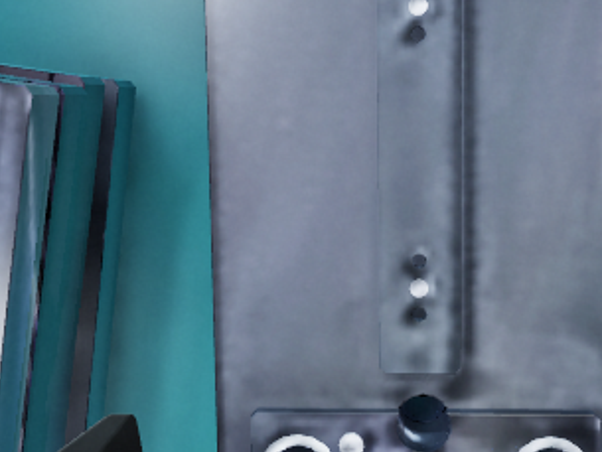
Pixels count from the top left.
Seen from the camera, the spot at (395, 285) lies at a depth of 13.3 centimeters.
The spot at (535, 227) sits 13.3 centimeters from the camera.
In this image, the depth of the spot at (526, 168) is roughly 13.2 centimeters.
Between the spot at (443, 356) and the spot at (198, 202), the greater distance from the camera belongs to the spot at (198, 202).
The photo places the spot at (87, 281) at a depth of 18.1 centimeters.
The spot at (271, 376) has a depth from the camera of 13.9 centimeters.
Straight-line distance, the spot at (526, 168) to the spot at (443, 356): 2.5 centimeters.
